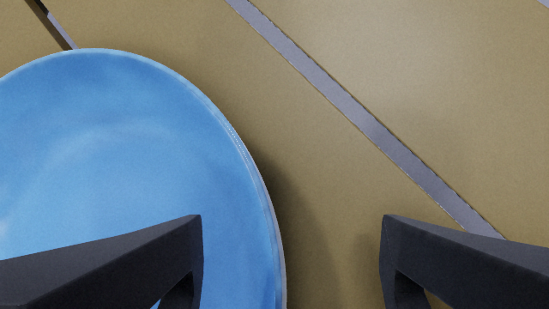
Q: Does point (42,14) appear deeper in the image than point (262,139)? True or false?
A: true
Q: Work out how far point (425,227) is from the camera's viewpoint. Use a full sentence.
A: Seen from the camera, point (425,227) lies at a depth of 0.089 meters.
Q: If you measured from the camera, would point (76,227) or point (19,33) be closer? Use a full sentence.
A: Of point (76,227) and point (19,33), the lower depth value goes to point (76,227).
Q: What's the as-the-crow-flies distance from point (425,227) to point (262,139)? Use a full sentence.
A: In the real scene, point (425,227) and point (262,139) are separated by 0.075 meters, point to point.
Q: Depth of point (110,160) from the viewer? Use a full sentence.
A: The photo places point (110,160) at a depth of 0.173 meters.
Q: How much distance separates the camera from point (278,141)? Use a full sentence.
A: By my estimate, point (278,141) is 0.154 meters from the camera.
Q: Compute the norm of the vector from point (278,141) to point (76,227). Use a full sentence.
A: The 3D distance between point (278,141) and point (76,227) comes to 0.076 meters.
